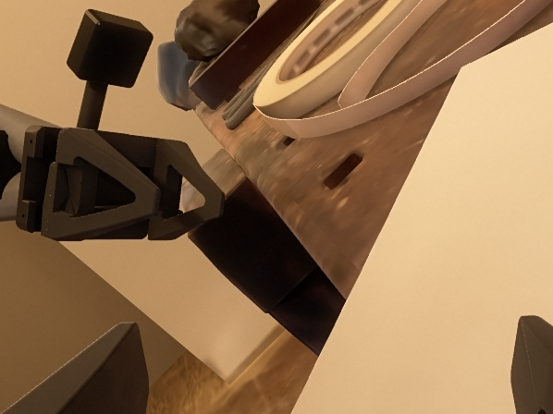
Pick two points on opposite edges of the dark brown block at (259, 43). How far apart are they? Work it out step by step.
Actual size ≈ 4.3 cm
Edge pixels: (246, 29), (270, 54)
Size in pixels = √((270 − 246)² + (54 − 29)²) = 35 px
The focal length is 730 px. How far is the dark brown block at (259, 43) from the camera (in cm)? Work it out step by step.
Distance = focal length × actual size ÷ size in pixels = 730 × 4.3 ÷ 35 = 89.7 cm
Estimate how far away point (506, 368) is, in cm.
19.8
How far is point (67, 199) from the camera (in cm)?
43.2
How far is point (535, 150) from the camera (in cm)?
27.0
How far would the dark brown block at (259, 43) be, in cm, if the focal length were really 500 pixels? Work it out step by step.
Distance = focal length × actual size ÷ size in pixels = 500 × 4.3 ÷ 35 = 61.4 cm
